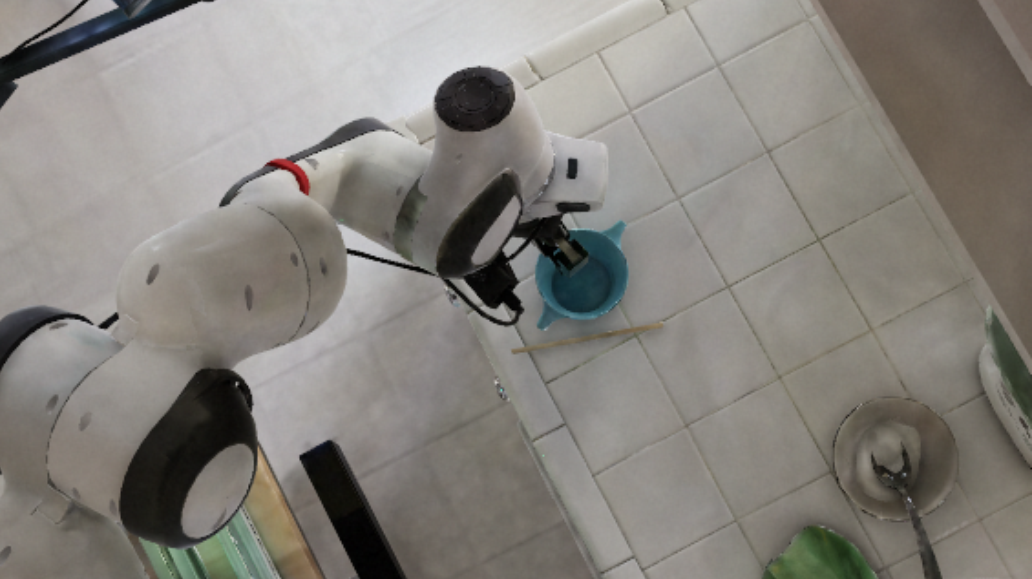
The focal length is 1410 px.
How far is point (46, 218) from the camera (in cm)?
257.4
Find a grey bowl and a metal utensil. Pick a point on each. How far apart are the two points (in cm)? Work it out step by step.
Grey bowl: pixel (930, 442), depth ≈ 145.6 cm
Metal utensil: pixel (930, 567), depth ≈ 138.5 cm
Difference in the image plane ≈ 11.8 cm
Depth difference = 145.6 - 138.5 = 7.1 cm
Straight-line distance = √(difference in the image plane² + depth difference²) = √(11.8² + 7.1²) = 13.8 cm
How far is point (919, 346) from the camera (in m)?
1.499
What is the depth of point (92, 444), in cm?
90.2
